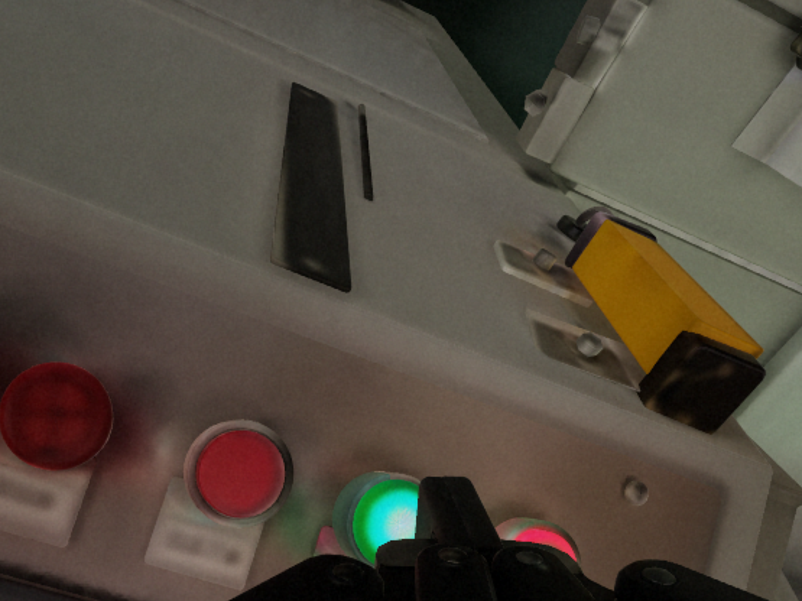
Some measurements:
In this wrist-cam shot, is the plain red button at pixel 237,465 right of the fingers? No
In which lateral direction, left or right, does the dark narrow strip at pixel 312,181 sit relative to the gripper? Left
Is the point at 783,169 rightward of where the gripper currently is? Yes
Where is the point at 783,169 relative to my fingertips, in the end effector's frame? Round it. Right 25 cm / up 8 cm / forward 32 cm
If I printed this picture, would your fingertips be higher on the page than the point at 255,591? Yes
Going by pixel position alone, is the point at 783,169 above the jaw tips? Yes
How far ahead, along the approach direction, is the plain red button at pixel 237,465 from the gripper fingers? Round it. About 4 cm
